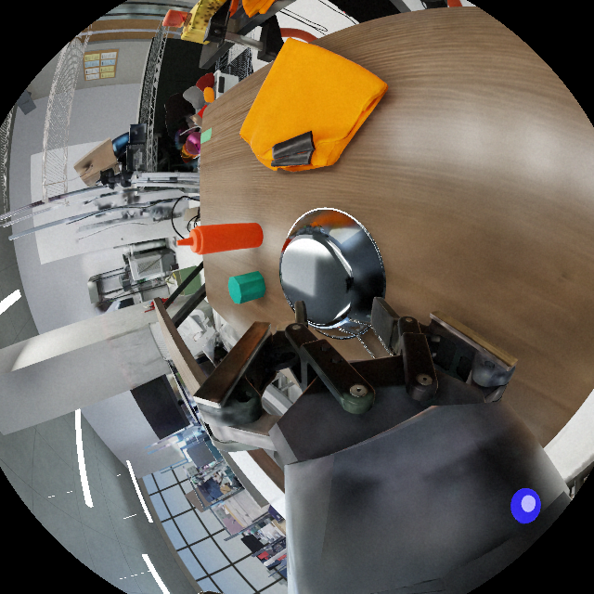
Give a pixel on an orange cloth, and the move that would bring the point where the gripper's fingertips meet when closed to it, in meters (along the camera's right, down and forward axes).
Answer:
(332, 99), offset (-0.001, -0.176, -0.023)

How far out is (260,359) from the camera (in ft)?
0.36

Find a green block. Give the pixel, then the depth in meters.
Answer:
(238,289), 0.303 meters

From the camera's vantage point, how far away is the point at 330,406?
0.239ft

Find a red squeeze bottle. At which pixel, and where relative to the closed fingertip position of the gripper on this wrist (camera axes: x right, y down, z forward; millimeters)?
(220,242), offset (-119, -71, 85)

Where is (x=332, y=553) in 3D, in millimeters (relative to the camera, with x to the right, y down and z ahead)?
(6, 43, 22)

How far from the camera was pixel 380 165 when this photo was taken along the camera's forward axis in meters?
0.16

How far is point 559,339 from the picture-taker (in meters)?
0.08

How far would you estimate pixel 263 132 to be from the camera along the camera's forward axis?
0.21 meters

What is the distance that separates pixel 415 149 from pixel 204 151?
0.41 meters

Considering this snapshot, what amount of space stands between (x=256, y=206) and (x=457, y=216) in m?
0.24

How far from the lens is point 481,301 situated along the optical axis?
0.13m

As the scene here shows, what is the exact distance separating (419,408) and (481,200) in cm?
13.3

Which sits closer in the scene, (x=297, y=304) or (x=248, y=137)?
(x=297, y=304)

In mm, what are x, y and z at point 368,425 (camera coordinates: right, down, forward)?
(22, 40, 64)

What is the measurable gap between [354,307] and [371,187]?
0.10m

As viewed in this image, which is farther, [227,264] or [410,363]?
[227,264]

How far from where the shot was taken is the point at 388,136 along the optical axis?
14.3cm

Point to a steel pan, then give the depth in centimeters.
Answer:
[336, 273], 19.2 centimeters

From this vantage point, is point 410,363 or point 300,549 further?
point 410,363

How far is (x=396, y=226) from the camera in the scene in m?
0.17
